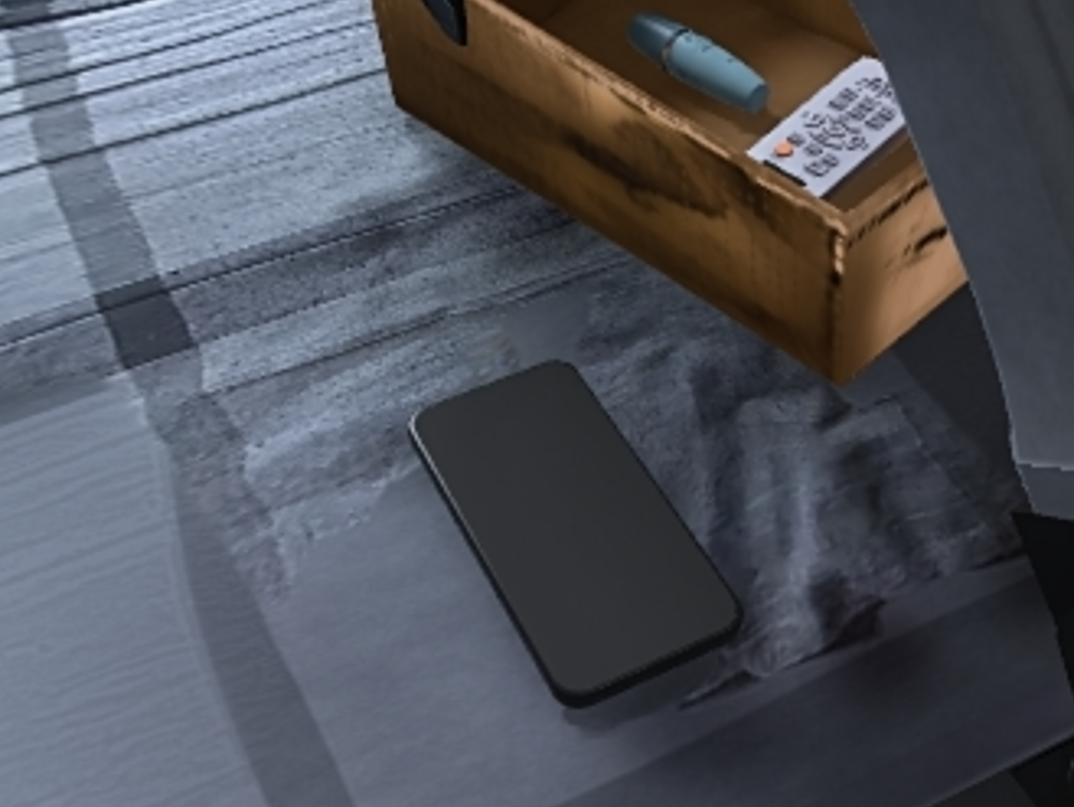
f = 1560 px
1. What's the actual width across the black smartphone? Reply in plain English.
The width across the black smartphone works out to 79mm.
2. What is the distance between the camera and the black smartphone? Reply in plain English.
Along the camera's viewing axis, the black smartphone is 576mm out.
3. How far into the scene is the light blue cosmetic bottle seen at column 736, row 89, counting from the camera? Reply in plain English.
From where the picture was taken, the light blue cosmetic bottle seen at column 736, row 89 is about 796mm away.
